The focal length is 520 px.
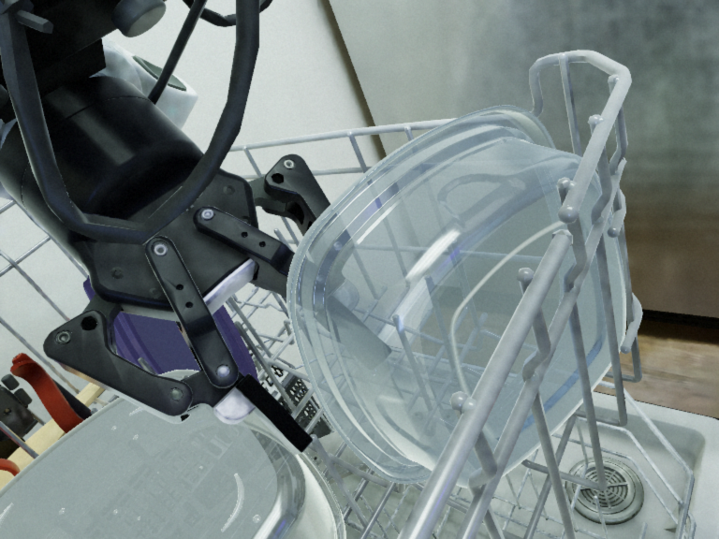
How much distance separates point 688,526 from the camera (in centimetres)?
52.7

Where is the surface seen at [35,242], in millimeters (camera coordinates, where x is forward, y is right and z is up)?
(603, -378, 31)

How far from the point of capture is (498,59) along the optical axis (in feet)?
2.52

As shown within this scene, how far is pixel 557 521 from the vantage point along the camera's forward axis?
1.774 ft

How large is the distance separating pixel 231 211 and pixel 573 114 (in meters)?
0.17

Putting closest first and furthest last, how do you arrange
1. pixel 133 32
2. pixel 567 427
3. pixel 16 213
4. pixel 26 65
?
pixel 26 65 → pixel 133 32 → pixel 567 427 → pixel 16 213

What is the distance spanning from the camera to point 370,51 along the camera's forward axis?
882 mm

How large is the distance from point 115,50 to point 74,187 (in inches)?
2.94

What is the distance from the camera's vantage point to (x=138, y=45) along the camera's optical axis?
2.200 ft

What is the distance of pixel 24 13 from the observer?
100 millimetres

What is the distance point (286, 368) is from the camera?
1.279 ft

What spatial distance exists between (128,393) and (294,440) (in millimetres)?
65

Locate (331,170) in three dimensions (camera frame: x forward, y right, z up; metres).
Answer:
(0.397, -0.021, 0.076)

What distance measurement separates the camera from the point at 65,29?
176mm

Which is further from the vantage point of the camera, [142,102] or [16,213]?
[16,213]

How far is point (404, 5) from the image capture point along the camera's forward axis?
2.604 ft

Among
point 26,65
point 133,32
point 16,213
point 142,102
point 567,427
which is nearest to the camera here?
point 26,65

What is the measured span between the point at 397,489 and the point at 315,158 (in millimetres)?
710

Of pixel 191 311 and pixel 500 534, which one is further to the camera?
pixel 191 311

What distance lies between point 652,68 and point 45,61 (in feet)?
2.34

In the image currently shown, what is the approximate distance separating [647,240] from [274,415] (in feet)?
2.64

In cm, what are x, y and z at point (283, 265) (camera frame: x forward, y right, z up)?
(22.9, -3.4, 0.2)

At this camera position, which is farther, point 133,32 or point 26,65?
point 133,32
